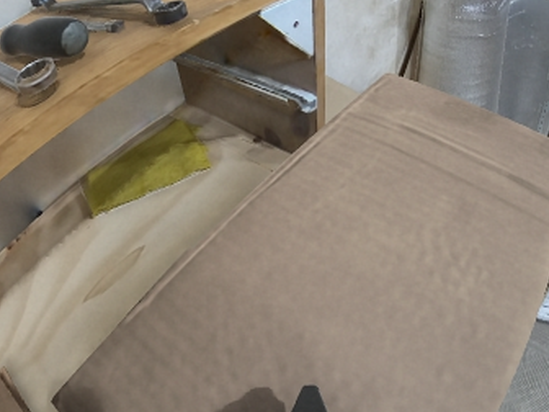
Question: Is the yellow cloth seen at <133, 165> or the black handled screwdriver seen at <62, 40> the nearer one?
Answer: Looks like the black handled screwdriver.

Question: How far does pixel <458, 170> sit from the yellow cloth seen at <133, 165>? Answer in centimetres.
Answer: I get 48.8 cm.

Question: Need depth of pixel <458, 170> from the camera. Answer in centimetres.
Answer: Roughly 21.2 cm from the viewpoint.

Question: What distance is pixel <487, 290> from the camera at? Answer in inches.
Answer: The camera is 6.3 in from pixel <487, 290>.

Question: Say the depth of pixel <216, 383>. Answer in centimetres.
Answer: I'd estimate 15.0 cm.

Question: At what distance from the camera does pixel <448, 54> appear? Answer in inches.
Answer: It's 45.3 in away.

